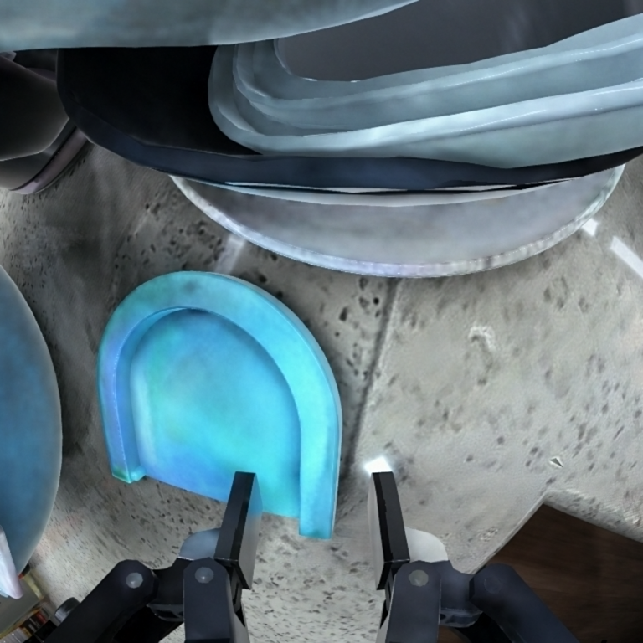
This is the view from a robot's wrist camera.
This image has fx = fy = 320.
> Is the spot at (425, 263) located more distant from the camera compared to the spot at (455, 527)? Reply YES or NO.
NO.
> So how far away from us is the spot at (349, 328) in this picture, in cm? Answer in a sentence.
That's 11.4 cm.
> Is it more than 12 cm from the camera to the spot at (532, 219)? Reply YES or NO.
NO.
> I'd like the distance from the camera to the spot at (60, 298). Measure in cm. Answer in a sentence.
The camera is 14.0 cm from the spot at (60, 298).
> Is it the spot at (216, 62) or the spot at (259, 437) that's farther from the camera? Answer in a sentence.
The farther one is the spot at (259, 437).
> What distance separates the spot at (349, 328) from the spot at (532, 219), in cm? Tell me briefly.
7.1 cm
